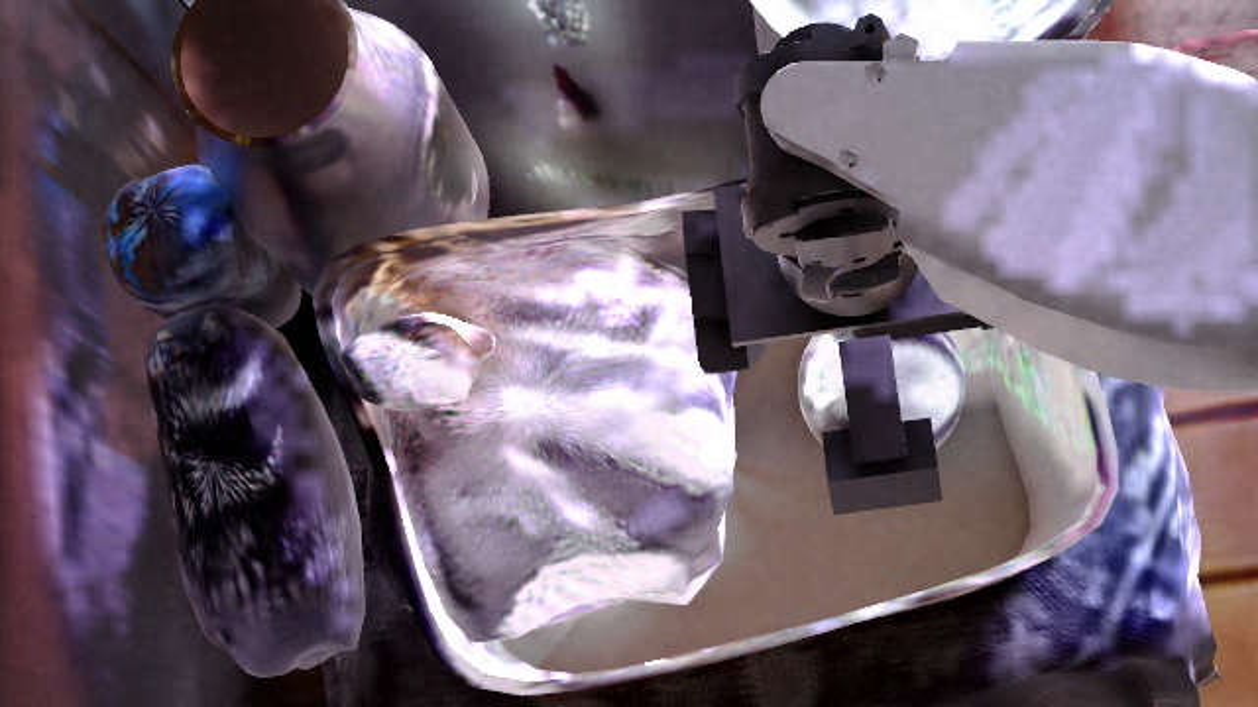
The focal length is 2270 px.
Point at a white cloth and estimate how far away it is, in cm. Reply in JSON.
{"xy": [523, 499], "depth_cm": 100.5}
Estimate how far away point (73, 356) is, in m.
1.101
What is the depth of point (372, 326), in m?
1.070
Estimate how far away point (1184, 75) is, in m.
0.704
